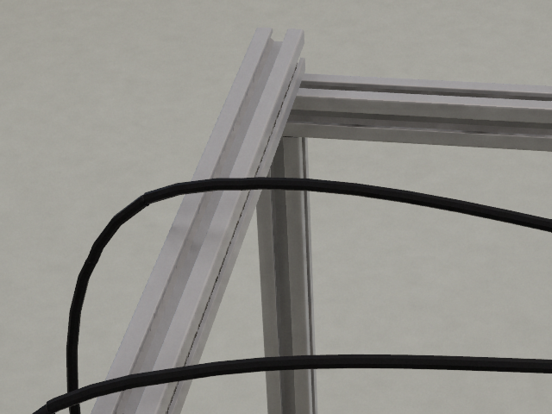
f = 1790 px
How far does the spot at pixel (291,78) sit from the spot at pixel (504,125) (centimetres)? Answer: 8.8 cm.
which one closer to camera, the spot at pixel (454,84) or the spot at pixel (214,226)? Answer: The spot at pixel (214,226).
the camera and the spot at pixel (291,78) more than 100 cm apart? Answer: Nope.
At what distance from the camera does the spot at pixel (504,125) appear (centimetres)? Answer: 72.5 cm.
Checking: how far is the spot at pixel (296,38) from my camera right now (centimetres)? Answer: 72.7 cm.
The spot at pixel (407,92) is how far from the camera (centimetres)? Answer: 73.5 cm.
